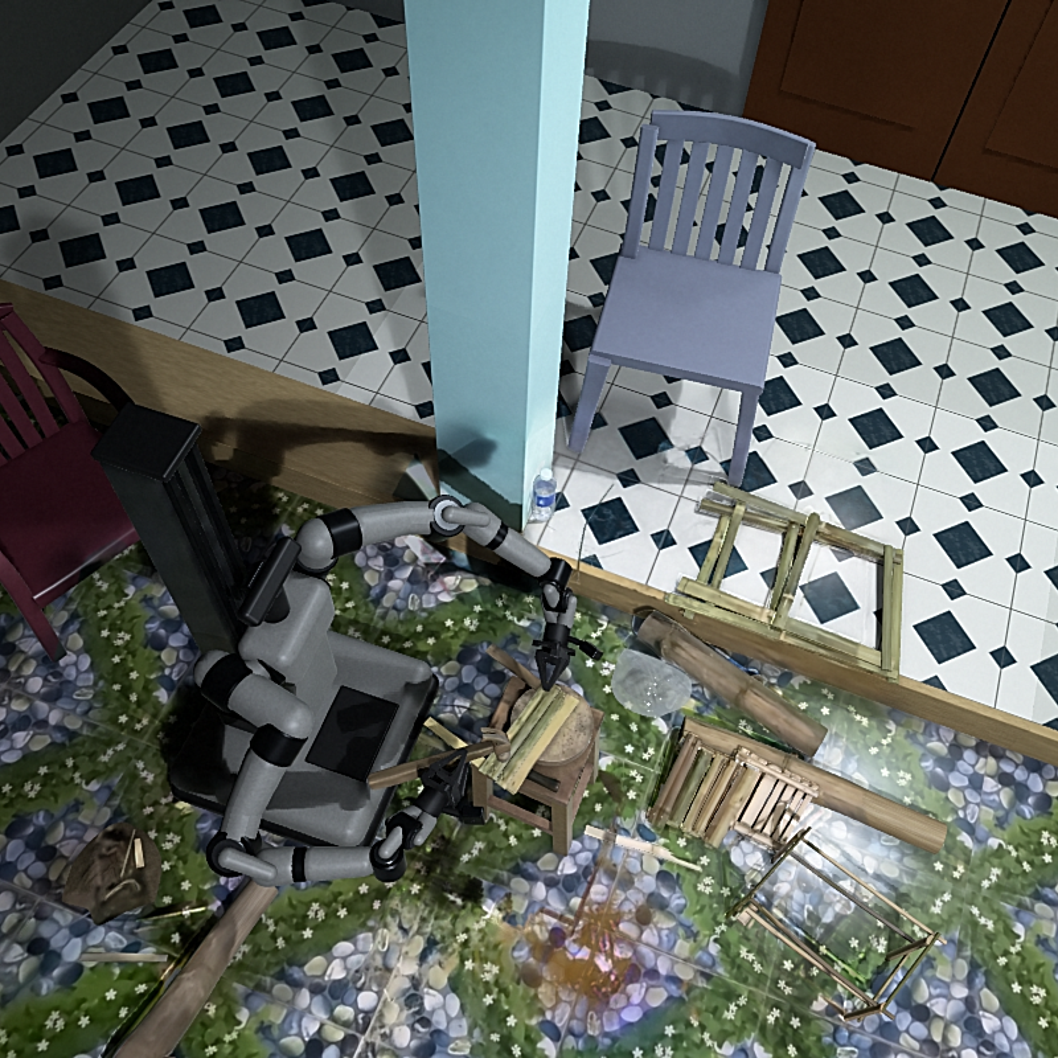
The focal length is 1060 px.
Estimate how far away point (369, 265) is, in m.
3.34
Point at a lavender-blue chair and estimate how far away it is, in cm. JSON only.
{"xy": [640, 320], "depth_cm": 268.3}
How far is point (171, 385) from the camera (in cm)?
303.0
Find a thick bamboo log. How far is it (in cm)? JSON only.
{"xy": [672, 643], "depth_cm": 274.6}
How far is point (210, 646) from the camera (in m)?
2.13
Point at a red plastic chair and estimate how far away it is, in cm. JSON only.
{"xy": [24, 508], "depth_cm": 260.5}
